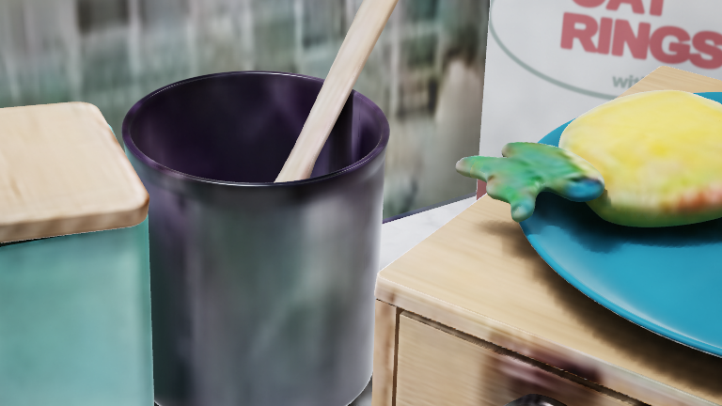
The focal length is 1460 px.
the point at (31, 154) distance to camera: 0.68 m
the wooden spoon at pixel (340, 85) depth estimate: 0.77 m
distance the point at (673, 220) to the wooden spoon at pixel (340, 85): 0.21 m
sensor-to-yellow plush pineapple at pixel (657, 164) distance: 0.63 m
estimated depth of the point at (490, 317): 0.59 m
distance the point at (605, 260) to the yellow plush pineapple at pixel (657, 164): 0.05 m
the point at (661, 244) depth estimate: 0.64 m
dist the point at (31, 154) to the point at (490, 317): 0.24 m
